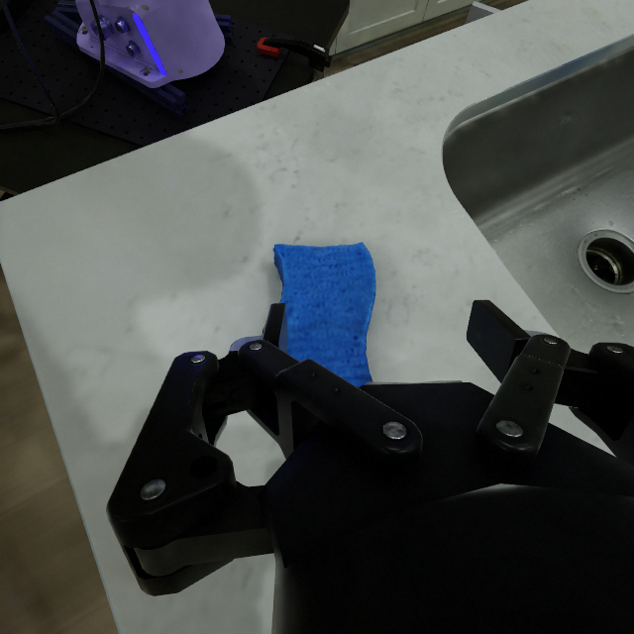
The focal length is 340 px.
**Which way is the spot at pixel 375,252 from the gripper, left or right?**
My answer: right.

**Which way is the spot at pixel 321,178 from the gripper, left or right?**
My answer: left.

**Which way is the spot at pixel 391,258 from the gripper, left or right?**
My answer: right.

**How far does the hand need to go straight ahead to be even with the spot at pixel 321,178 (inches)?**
6.2 in ahead.

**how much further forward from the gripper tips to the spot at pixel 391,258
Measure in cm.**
10.6 cm or so.

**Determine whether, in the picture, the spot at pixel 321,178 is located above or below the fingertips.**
In the picture, the spot at pixel 321,178 is above the fingertips.

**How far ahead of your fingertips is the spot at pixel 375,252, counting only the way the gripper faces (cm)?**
Roughly 11.0 cm ahead of the tips.

